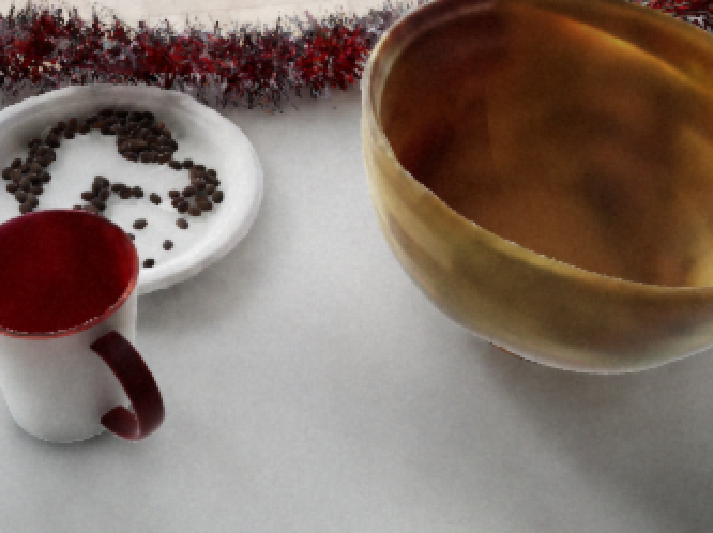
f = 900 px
(1) Find the depth of the white plate at column 219, row 191. No need to be exact. Answer in a sentence.
Solution: The white plate at column 219, row 191 sits about 67 centimetres away.
(2) Could you tell me how far apart the wooden bowl at column 566, row 249 and the white plate at column 219, row 191 really are? No need to be exact. Tell me briefly.
Solution: Around 26 centimetres, point to point.
(3) how far away is the point at column 206, row 285 from the point at column 649, row 501
No need to be exact. Tell me briefly.
Solution: roughly 31 centimetres
(4) The wooden bowl at column 566, row 249 is how far from the camera? No need to be exact. Tell me briefly.
Solution: Somewhere near 66 centimetres.
